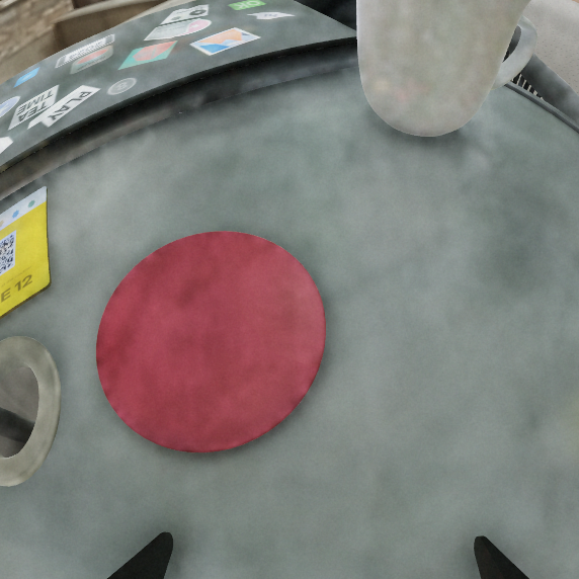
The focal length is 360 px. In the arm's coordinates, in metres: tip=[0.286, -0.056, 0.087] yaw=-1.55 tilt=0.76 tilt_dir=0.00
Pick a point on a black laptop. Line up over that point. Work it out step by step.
Black laptop: pixel (90, 79)
Where the gripper would land: (322, 529)
Error right in the image ~ -0.191 m
Error up in the image ~ 0.260 m
Image right, in the arm's axes = (cos(yaw), sin(yaw)) = (cos(-1.55), sin(-1.55)) = (0.021, -1.000)
Image up, in the arm's axes = (-sin(yaw), cos(yaw)) = (1.000, 0.021)
Move = error right * image right + error up * image up = -0.191 * (0.021, -1.000) + 0.260 * (1.000, 0.021) = (0.256, 0.196) m
Target = tip + move = (0.286, -0.056) + (0.256, 0.196) = (0.542, 0.140) m
Distance to move = sqrt(0.256**2 + 0.196**2) = 0.322 m
Already lined up (within 0.02 m)? 0.322 >= 0.02, so no
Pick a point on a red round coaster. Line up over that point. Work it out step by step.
Red round coaster: pixel (190, 339)
Where the gripper would land: (322, 529)
Error right in the image ~ -0.049 m
Error up in the image ~ 0.062 m
Image right, in the arm's axes = (cos(yaw), sin(yaw)) = (cos(-1.55), sin(-1.55)) = (0.021, -1.000)
Image up, in the arm's axes = (-sin(yaw), cos(yaw)) = (1.000, 0.021)
Move = error right * image right + error up * image up = -0.049 * (0.021, -1.000) + 0.062 * (1.000, 0.021) = (0.061, 0.050) m
Target = tip + move = (0.286, -0.056) + (0.061, 0.050) = (0.347, -0.006) m
Distance to move = sqrt(0.061**2 + 0.050**2) = 0.079 m
Already lined up (within 0.02 m)? 0.079 >= 0.02, so no
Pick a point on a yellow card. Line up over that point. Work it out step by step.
Yellow card: pixel (17, 258)
Where the gripper would land: (322, 529)
Error right in the image ~ -0.169 m
Error up in the image ~ 0.101 m
Image right, in the arm's axes = (cos(yaw), sin(yaw)) = (cos(-1.55), sin(-1.55)) = (0.021, -1.000)
Image up, in the arm's axes = (-sin(yaw), cos(yaw)) = (1.000, 0.021)
Move = error right * image right + error up * image up = -0.169 * (0.021, -1.000) + 0.101 * (1.000, 0.021) = (0.097, 0.171) m
Target = tip + move = (0.286, -0.056) + (0.097, 0.171) = (0.383, 0.115) m
Distance to move = sqrt(0.097**2 + 0.171**2) = 0.197 m
Already lined up (within 0.02 m)? 0.197 >= 0.02, so no
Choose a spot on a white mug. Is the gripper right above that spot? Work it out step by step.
White mug: pixel (448, 33)
Where the gripper would land: (322, 529)
Error right in the image ~ 0.053 m
Error up in the image ~ 0.175 m
Image right, in the arm's axes = (cos(yaw), sin(yaw)) = (cos(-1.55), sin(-1.55)) = (0.021, -1.000)
Image up, in the arm's axes = (-sin(yaw), cos(yaw)) = (1.000, 0.021)
Move = error right * image right + error up * image up = 0.053 * (0.021, -1.000) + 0.175 * (1.000, 0.021) = (0.176, -0.049) m
Target = tip + move = (0.286, -0.056) + (0.176, -0.049) = (0.462, -0.105) m
Distance to move = sqrt(0.176**2 + (-0.049)**2) = 0.183 m
Lined up (within 0.02 m)? 0.183 >= 0.02, so no
